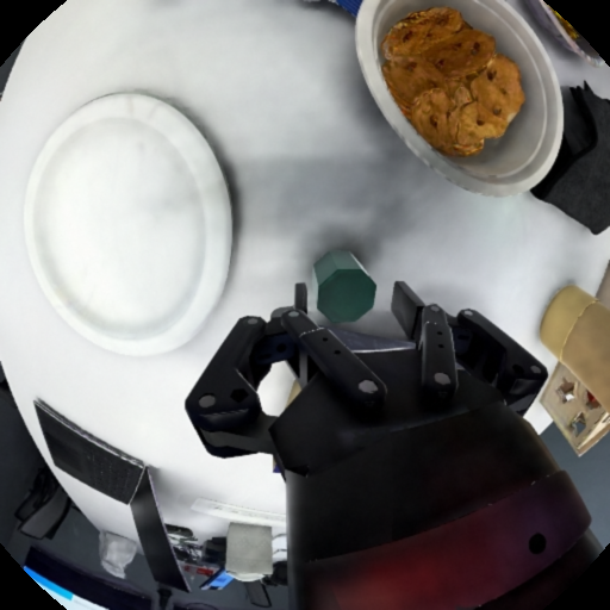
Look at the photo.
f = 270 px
Tell me if the white paper plate @ (145, 286) is farther away than the green block @ (348, 296). -> Yes.
In this picture, how far from the camera is the brown snack @ (404, 78)? Report lengths in centimeters. -> Approximately 12 cm.
What's the camera depth reading for the spot at pixel (97, 156)? Report lengths in centimeters. -> Approximately 14 cm.
Let me know the depth of the spot at pixel (80, 169). Report lengths in centimeters. -> Approximately 14 cm.
depth check: the spot at pixel (73, 181) vs the spot at pixel (111, 95), which is farther -> The spot at pixel (73, 181).
The spot at pixel (536, 275) or the spot at pixel (340, 149): which one is farther away from the camera? -> The spot at pixel (536, 275).
